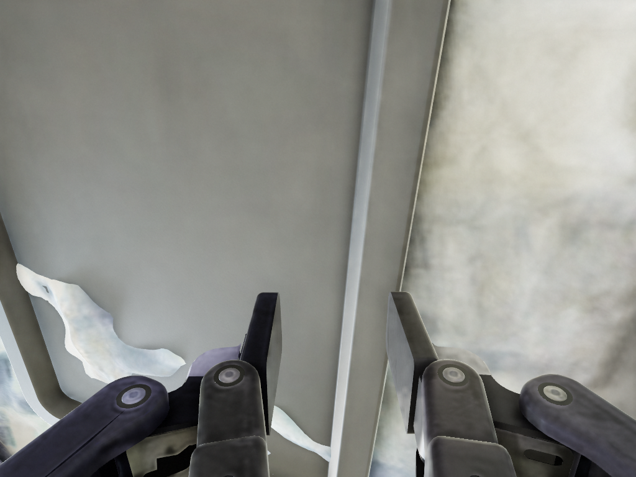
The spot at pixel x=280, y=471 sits 0.262 meters from the camera.
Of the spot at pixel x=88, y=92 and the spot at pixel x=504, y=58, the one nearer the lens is the spot at pixel x=504, y=58.
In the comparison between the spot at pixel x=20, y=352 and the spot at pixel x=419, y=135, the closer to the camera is the spot at pixel x=419, y=135.
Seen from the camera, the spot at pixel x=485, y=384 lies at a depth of 0.094 meters.
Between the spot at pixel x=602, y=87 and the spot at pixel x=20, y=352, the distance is 0.343 meters.
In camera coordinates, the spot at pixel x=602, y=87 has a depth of 0.123 meters.
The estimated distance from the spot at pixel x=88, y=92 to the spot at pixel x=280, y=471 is 0.234 meters.
